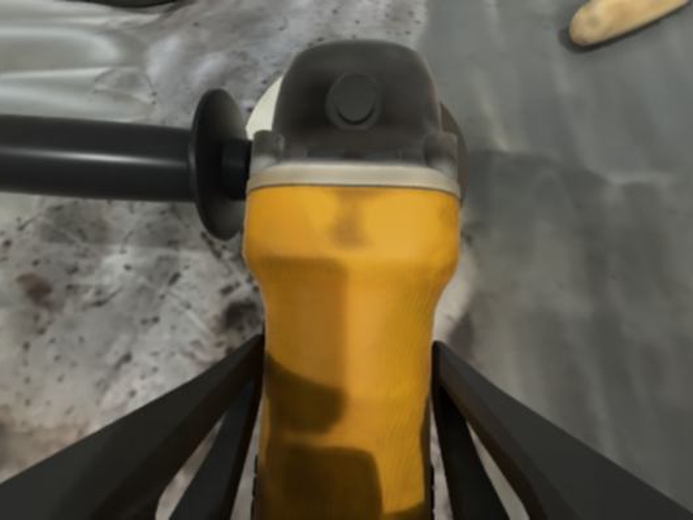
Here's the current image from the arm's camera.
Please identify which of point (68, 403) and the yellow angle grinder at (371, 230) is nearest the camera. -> the yellow angle grinder at (371, 230)
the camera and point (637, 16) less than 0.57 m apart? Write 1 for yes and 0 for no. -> 1
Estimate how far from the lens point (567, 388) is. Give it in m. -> roughly 0.193 m
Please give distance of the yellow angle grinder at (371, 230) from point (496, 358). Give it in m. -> roughly 0.157 m
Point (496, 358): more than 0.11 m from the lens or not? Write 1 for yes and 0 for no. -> 1
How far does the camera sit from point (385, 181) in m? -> roughly 0.088 m
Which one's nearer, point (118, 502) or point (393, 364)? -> point (118, 502)
